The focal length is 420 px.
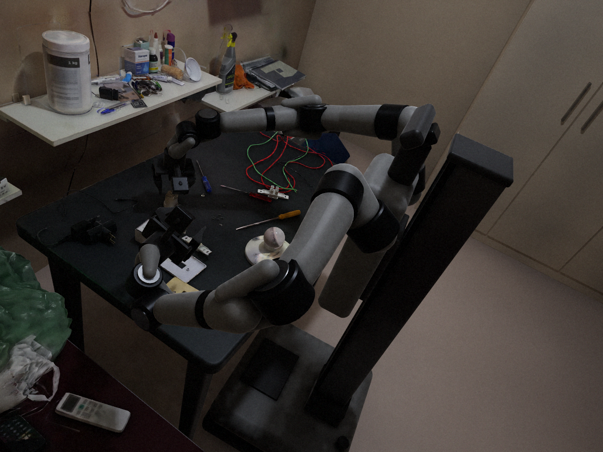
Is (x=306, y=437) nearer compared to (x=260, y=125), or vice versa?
(x=260, y=125)

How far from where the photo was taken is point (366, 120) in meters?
1.019

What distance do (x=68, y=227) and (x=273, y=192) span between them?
23.77 inches

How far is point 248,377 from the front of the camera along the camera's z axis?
1.441 metres

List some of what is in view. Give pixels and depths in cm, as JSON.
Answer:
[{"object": "white plastic bag", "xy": [15, 385], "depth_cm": 82.4}, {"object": "white air conditioner remote control", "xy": [73, 408], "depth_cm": 86.9}, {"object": "white cylindrical canister", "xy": [66, 83], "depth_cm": 123.3}]

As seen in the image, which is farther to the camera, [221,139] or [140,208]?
[221,139]

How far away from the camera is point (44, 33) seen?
1186 millimetres

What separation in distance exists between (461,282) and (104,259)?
81.09 inches

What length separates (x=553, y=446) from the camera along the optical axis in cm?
181.5

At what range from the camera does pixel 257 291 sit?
59.8 centimetres

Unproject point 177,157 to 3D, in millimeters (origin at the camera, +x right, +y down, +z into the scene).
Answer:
(-322, -179, 1078)

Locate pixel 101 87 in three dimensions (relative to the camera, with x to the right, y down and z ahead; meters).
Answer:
(-0.675, -0.467, 1.403)

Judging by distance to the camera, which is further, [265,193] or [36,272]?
[36,272]

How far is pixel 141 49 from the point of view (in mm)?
1581

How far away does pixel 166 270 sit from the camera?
3.411 feet

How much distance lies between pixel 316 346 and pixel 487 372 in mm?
967

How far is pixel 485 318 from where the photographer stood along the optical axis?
2296mm

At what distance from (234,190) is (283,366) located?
66.0 centimetres
